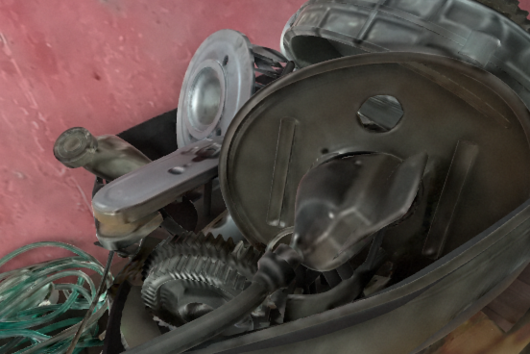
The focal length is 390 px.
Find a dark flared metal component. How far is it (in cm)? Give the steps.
Position in the image: (369, 187)
Edges: (251, 281), (397, 157)
Size in the image = √((397 − 251)² + (281 − 157)²) = 192 px
Physical size ≈ 8.9 cm
Distance = focal length × physical size ÷ size in the image = 390 × 8.9 ÷ 192 = 18.1 cm
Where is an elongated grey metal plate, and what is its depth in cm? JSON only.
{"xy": [120, 210], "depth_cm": 21.5}
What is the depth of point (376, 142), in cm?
20.4
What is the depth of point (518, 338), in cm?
23.2
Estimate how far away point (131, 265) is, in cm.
23.5
